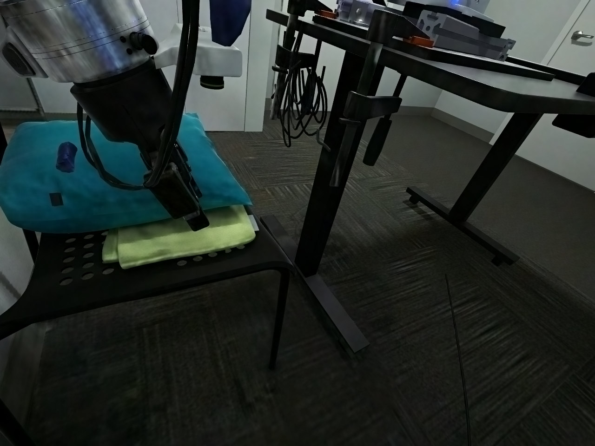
d(point x=30, y=82, the black chair at x=168, y=278) ... 170.4 centimetres
the black chair at x=168, y=278 range from camera ... 35.9 centimetres
point x=440, y=16 distance from point x=464, y=79 ... 16.7 centimetres
depth of point x=440, y=16 ... 38.9 centimetres
point x=126, y=20 depth (from camera) ... 19.3 centimetres
point x=193, y=149 range from camera ... 44.7 centimetres
closer: point x=489, y=248 or point x=464, y=79 ... Point x=464, y=79
spatial distance point x=126, y=20 to point x=193, y=149 ... 26.0 centimetres
